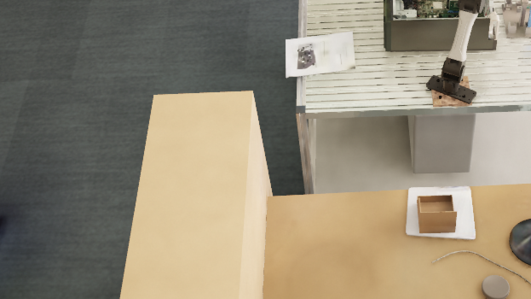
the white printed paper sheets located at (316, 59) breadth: 0.30 metres
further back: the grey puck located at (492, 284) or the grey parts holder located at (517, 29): The grey parts holder
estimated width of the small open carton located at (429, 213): 0.14 metres
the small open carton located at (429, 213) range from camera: 3.27 metres
